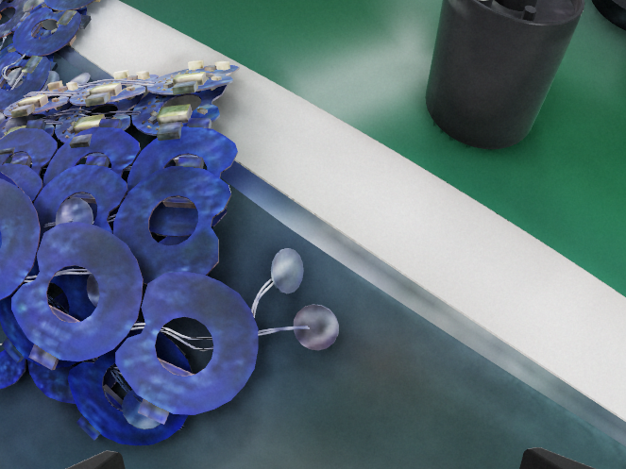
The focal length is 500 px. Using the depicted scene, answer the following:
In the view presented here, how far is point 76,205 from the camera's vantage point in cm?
17.6

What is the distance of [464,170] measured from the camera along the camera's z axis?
0.225m

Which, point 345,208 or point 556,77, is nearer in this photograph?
point 345,208

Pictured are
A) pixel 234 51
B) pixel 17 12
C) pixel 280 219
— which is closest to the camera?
pixel 280 219

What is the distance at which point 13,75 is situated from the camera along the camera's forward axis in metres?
0.257

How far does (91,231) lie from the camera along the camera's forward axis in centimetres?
16.3

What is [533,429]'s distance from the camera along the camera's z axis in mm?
166

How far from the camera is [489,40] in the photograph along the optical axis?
0.561 ft

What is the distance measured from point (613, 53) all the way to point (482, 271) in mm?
185

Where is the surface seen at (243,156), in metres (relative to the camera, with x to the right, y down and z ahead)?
(-0.033, -0.037, 0.230)

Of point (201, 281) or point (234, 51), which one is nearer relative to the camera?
point (201, 281)

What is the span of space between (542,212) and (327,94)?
123 mm

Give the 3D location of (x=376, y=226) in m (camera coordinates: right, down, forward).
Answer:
(0.027, -0.003, 0.210)

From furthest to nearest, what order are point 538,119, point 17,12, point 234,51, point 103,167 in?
point 17,12 > point 234,51 > point 538,119 > point 103,167

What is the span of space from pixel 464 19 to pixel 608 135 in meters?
0.120

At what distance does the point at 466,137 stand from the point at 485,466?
5.75 inches

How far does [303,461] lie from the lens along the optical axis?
0.547ft

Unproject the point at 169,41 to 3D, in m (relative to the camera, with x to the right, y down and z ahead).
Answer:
(-0.086, -0.114, 0.270)

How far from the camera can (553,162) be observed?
22.4 centimetres

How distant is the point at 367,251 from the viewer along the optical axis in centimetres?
20.5

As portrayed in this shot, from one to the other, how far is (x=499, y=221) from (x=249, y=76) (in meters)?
0.147

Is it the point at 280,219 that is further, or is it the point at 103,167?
the point at 280,219

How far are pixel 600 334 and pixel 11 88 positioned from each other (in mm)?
337
